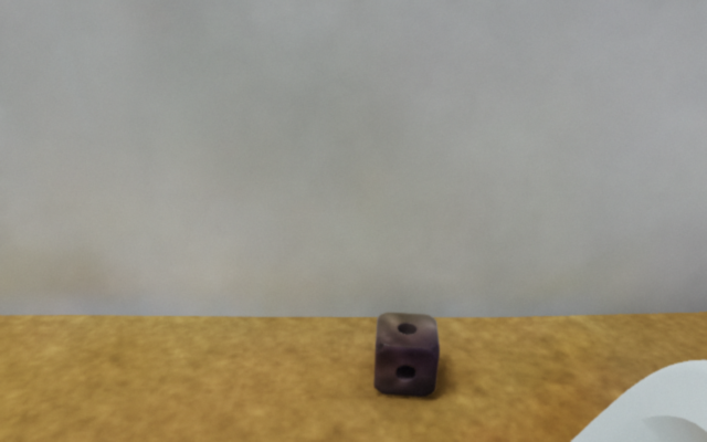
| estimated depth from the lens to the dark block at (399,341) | 304 millimetres |
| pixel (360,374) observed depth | 334 millimetres |
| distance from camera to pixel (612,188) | 348 millimetres |
